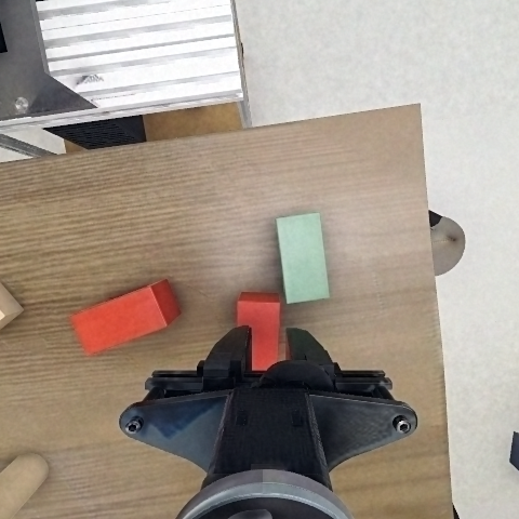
How far are the wooden cylinder at (17, 475) and the green arch at (308, 269) from each other? (Unit: cm) They're about 27.2 centimetres apart.
will need to grip the red arch at (97, 331), how wide is it
(Unit: cm) I'd put it at 3.0 centimetres.
Roughly how long would you say the green arch at (308, 269) is? (Unit: cm) Around 5.8 centimetres, longest side.
I'm about to grab the green arch at (308, 269). How wide is it? (Unit: cm) 3.0 centimetres
